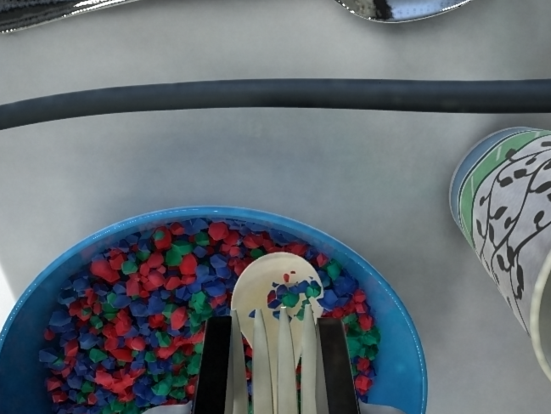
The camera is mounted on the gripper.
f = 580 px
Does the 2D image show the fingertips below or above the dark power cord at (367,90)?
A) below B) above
A
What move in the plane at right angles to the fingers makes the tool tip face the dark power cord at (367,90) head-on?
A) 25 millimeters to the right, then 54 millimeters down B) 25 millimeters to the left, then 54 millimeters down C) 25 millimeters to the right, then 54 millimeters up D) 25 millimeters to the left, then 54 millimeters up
C
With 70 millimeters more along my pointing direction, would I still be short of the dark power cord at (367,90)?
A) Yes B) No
B
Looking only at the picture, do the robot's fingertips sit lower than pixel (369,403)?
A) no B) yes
A
